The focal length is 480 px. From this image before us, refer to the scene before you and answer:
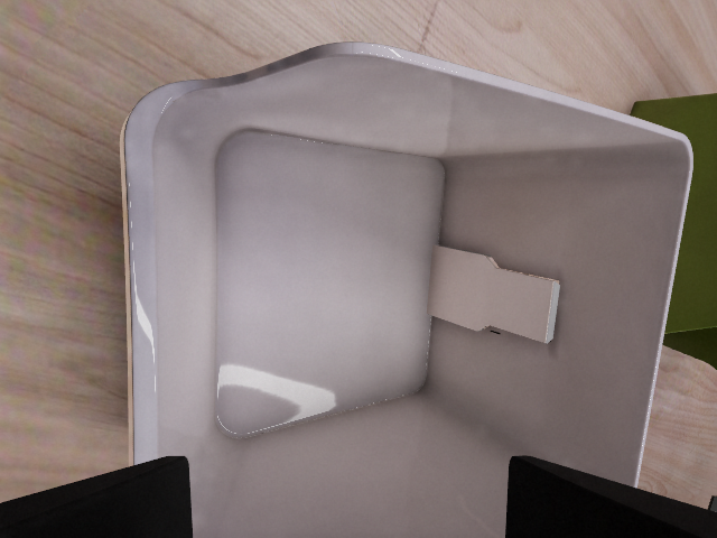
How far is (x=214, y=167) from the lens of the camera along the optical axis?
0.172 metres

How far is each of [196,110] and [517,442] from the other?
178mm

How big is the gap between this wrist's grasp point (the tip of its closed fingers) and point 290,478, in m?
0.121

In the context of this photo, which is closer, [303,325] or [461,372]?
[303,325]

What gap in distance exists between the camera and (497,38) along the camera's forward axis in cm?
24.8

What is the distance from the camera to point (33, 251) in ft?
0.500

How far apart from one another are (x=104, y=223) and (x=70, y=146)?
0.086ft

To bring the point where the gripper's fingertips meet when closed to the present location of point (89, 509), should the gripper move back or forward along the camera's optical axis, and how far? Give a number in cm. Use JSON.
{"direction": "back", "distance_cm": 2.5}

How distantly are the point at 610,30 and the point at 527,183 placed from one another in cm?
17.5

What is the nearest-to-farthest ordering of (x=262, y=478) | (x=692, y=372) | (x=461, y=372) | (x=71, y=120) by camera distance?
(x=71, y=120), (x=262, y=478), (x=461, y=372), (x=692, y=372)

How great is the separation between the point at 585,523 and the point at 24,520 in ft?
0.150

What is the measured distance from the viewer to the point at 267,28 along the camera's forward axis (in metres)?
0.181

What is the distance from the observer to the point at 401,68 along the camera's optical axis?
0.086 m

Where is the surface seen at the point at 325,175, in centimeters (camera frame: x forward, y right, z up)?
(19.9, -1.4, 3.9)

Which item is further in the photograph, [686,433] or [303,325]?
[686,433]

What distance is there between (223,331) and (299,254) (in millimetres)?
43

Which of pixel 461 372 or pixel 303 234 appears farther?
pixel 461 372

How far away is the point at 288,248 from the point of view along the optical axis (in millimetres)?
196

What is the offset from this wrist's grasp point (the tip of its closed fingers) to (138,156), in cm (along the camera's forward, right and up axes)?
(4.5, -5.0, 5.8)

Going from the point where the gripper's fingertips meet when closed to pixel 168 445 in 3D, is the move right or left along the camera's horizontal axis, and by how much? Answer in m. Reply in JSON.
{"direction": "left", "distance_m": 0.052}

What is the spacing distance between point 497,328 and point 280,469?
10.9 cm

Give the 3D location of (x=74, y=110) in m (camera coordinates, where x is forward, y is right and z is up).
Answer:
(0.152, -0.090, 0.050)

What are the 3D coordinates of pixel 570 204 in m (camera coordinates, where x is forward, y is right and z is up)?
(0.183, 0.081, 0.025)

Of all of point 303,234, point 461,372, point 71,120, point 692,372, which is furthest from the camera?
point 692,372

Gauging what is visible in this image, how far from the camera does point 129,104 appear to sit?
16.0 cm

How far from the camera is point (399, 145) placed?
0.635 feet

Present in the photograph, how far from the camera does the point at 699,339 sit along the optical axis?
1.211ft
